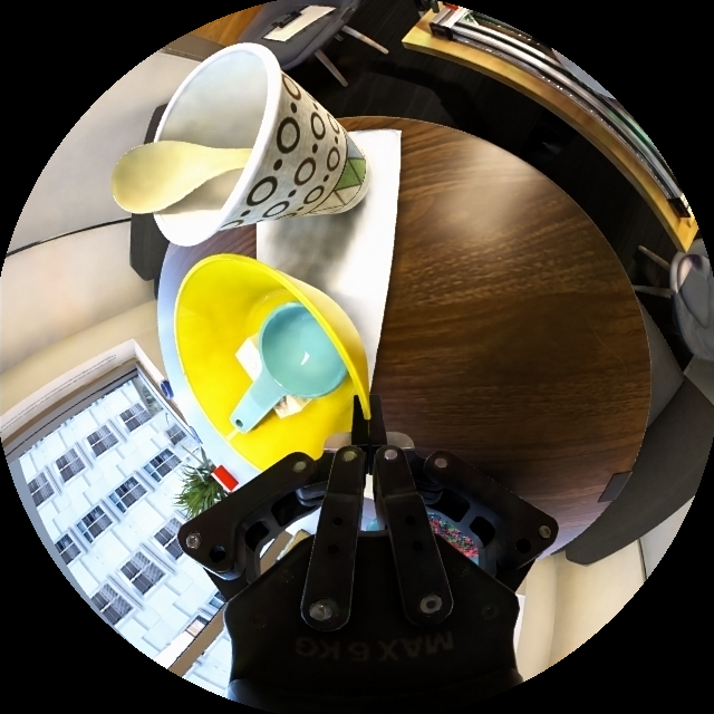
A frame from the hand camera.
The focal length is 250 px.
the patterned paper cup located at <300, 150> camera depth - 6.6 centimetres
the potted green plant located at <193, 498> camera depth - 70.1 centimetres
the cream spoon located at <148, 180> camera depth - 6.9 centimetres
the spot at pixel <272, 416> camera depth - 22.1 centimetres
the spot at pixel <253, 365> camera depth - 18.4 centimetres
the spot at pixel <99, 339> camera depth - 86.5 centimetres
